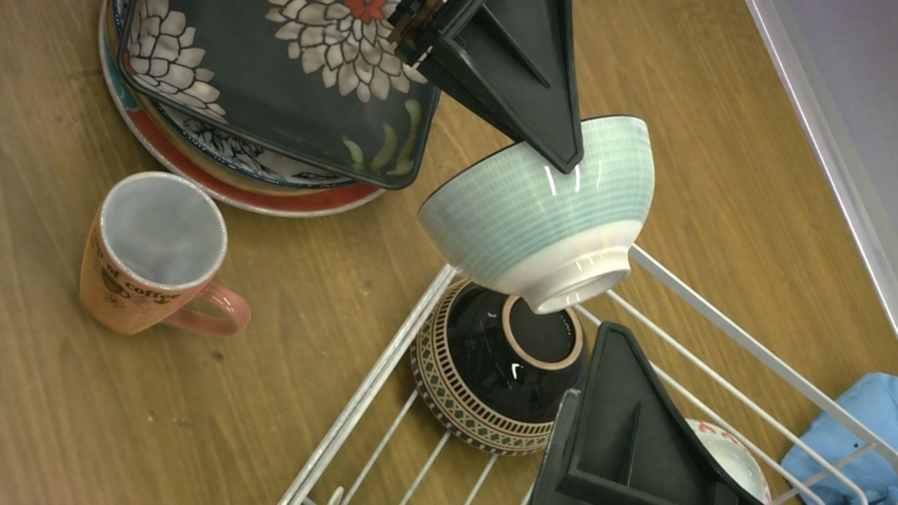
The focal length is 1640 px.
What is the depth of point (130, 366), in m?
0.92
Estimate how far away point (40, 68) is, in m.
0.98
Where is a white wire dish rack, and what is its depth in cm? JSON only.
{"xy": [736, 332], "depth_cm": 96.7}
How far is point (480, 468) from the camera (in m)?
0.99
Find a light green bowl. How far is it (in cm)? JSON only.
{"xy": [577, 255], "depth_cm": 71.3}
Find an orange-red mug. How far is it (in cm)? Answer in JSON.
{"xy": [163, 247], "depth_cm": 92.9}
